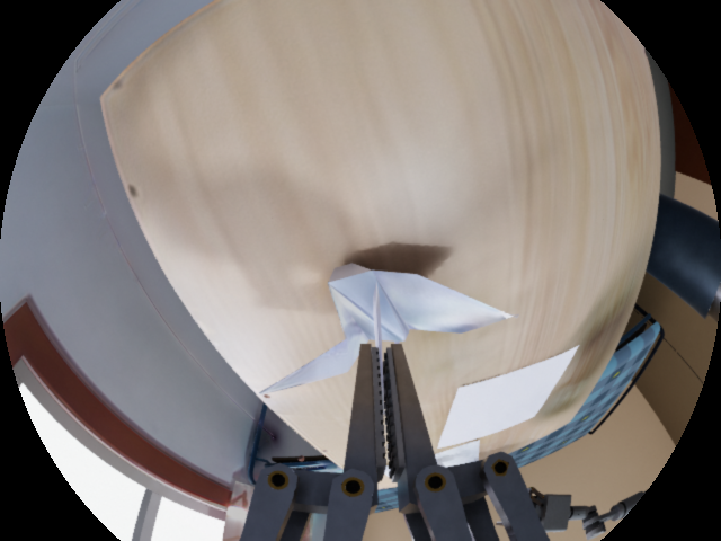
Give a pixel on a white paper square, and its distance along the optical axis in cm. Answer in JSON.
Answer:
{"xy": [524, 386], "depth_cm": 27.9}

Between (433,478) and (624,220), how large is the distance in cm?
33.1

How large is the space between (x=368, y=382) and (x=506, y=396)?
0.320 meters

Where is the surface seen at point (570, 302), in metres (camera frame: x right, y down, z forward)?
(0.242, 0.037, 0.214)

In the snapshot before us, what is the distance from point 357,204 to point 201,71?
15.0 cm

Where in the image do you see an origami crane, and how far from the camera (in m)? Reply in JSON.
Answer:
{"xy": [377, 320], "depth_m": 0.126}

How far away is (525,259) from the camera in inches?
7.26

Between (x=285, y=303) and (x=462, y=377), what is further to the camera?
(x=462, y=377)

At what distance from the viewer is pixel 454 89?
12.4 centimetres

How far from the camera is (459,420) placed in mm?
302

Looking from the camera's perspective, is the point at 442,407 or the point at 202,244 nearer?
the point at 202,244

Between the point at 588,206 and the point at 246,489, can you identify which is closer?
the point at 588,206

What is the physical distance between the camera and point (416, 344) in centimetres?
22.0

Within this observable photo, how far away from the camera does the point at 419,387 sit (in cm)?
25.3

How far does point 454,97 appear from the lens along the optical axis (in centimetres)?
12.6

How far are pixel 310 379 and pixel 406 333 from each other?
0.221 feet

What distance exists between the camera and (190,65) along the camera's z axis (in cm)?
10.2

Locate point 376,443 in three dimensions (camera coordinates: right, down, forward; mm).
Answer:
(5, 54, 64)

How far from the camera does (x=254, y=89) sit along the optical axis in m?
0.118
